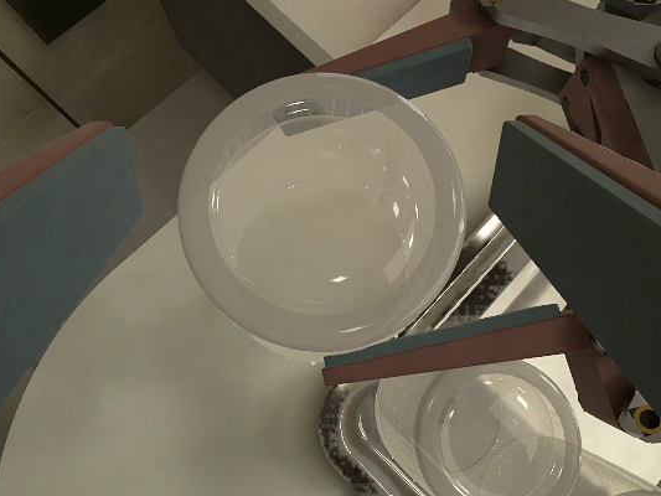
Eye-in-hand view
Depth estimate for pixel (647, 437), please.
0.097 m.
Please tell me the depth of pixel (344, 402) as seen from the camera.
0.264 m.
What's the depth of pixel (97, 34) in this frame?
0.561 m.
